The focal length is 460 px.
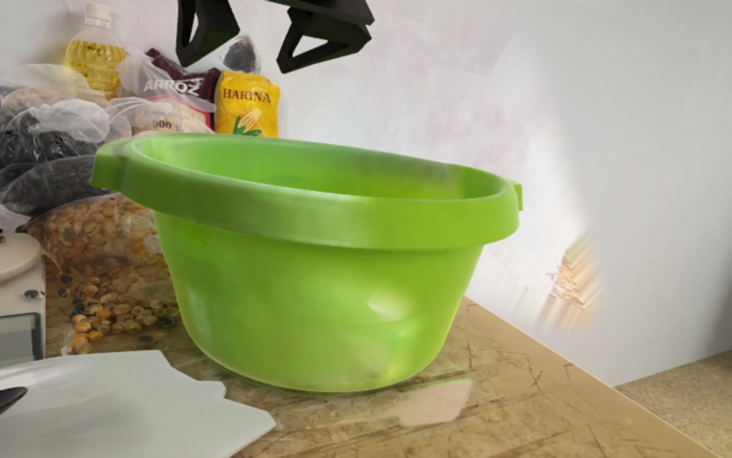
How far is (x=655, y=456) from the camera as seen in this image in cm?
26.0

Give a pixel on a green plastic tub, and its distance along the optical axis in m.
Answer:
[386,269], 0.229 m

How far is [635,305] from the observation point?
1765 millimetres

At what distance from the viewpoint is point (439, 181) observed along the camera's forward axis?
394 millimetres

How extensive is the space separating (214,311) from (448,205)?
0.14 meters

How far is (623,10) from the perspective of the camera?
127.8 cm

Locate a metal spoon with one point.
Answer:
(5, 394)

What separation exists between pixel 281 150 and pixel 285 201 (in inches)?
9.33

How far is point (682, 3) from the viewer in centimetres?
140.3

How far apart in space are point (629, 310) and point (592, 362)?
24.8 centimetres

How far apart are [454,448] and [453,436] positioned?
1.0cm

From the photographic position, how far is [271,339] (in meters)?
0.25

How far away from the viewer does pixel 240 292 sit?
23.7cm

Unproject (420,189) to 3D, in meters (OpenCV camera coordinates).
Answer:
(0.049, -0.035, 0.409)

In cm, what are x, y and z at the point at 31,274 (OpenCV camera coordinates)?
(-22.8, 3.1, 31.2)

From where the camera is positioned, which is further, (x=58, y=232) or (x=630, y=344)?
(x=630, y=344)

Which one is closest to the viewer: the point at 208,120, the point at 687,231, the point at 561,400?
the point at 561,400

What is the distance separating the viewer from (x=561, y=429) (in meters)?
0.27

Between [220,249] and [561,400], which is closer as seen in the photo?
[220,249]

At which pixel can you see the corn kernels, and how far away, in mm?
(83, 347), 280 mm
